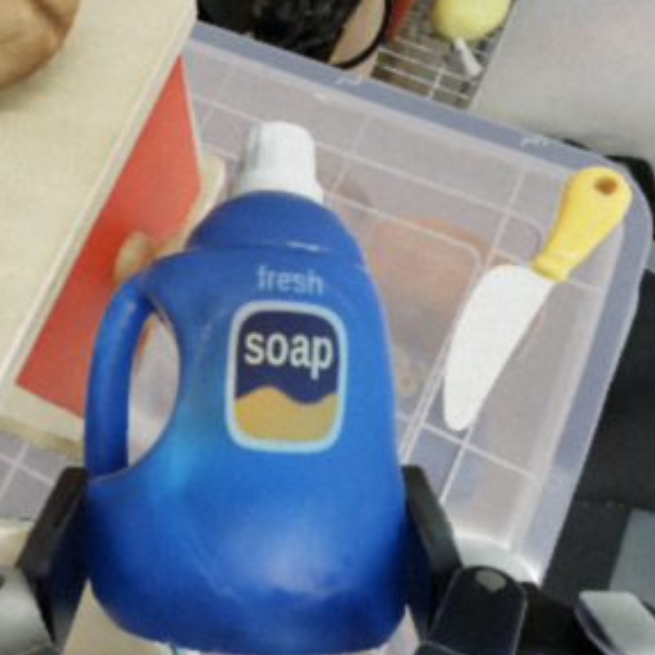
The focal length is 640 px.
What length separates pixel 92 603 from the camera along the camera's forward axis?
9.32 inches

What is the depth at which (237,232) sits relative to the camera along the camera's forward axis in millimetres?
143

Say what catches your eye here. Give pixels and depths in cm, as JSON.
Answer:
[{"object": "knife", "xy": [516, 292], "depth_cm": 28.0}]

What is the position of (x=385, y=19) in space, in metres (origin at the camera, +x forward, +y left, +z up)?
(0.470, -0.037, 0.225)

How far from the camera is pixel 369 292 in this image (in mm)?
149

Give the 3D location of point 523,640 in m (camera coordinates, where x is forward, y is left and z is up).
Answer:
(0.108, -0.030, -0.050)

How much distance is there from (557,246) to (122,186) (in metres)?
0.180

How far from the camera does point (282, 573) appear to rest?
0.119 metres

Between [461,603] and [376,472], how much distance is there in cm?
3.3

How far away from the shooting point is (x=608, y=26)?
0.908m

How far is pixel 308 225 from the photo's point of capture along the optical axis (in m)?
0.145

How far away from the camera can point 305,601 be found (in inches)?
4.70

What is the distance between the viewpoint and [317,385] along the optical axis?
134 mm

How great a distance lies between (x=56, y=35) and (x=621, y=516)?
333 mm
